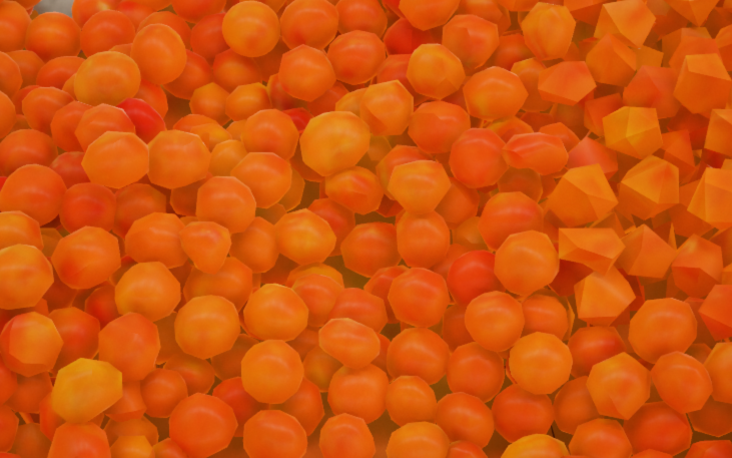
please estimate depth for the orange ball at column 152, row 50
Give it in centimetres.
92.4 cm or so.
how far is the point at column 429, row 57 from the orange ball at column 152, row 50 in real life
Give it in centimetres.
It comes to 14.1 cm.
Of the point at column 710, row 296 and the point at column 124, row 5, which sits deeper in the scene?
The point at column 124, row 5, by depth.
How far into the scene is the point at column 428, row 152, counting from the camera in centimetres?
Looks like 89.4 cm.
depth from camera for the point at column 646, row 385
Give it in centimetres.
The depth is 82.3 cm.
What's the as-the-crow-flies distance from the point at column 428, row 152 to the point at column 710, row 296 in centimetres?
That's roughly 15.7 cm.
